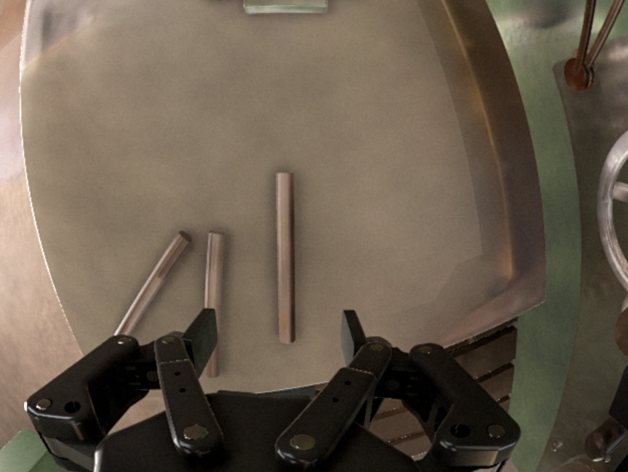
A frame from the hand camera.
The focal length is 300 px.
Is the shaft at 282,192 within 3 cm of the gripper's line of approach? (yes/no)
No
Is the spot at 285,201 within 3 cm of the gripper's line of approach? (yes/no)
No
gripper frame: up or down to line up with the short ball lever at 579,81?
It's up.
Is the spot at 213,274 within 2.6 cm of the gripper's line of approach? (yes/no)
No
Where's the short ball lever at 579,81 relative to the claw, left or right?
Confirmed: right.
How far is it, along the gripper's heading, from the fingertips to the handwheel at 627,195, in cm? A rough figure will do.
5 cm ahead.
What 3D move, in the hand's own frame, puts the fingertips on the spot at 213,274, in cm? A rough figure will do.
Go 5 cm left, 1 cm up and 5 cm forward.
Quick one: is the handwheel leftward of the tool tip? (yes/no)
No
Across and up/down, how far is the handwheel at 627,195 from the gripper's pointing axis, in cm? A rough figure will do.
Shift 39 cm right and 7 cm up.
